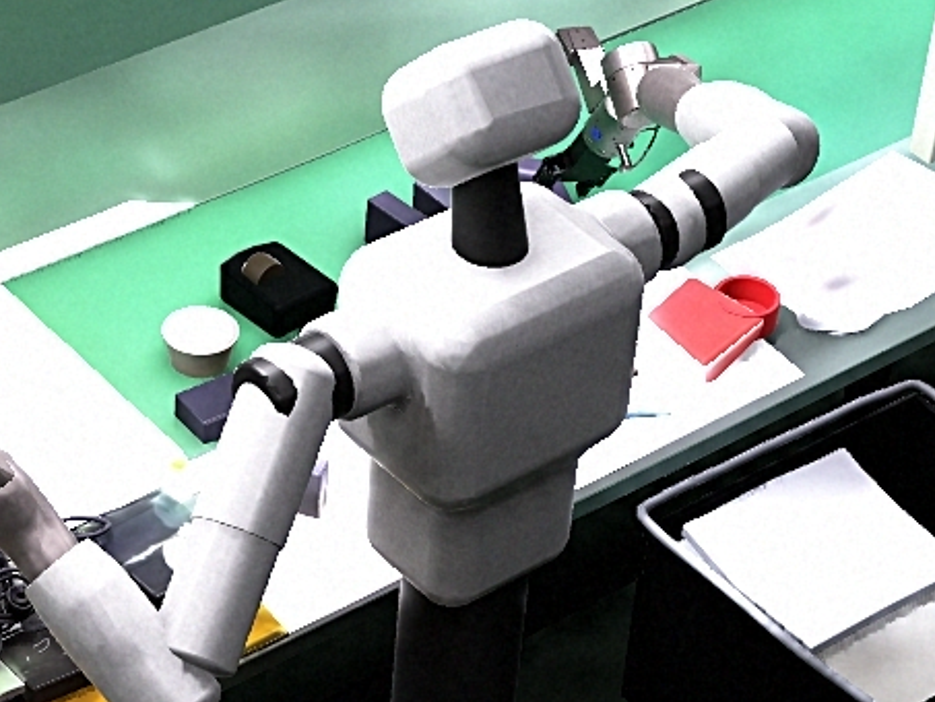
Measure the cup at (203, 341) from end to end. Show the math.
Actual size: about 8.0 cm
Edge pixels: (165, 341), (237, 341)
Size in the image = 237 - 165 = 72 px
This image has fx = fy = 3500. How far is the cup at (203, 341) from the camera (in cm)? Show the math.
Distance from the camera = focal length * actual size / size in the image = 3500 * 8.0 / 72 = 388.9 cm
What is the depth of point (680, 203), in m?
3.424
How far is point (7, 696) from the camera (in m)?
3.477
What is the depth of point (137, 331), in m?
3.983
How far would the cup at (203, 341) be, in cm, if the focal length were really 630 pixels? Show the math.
Distance from the camera = focal length * actual size / size in the image = 630 * 8.0 / 72 = 70.0 cm
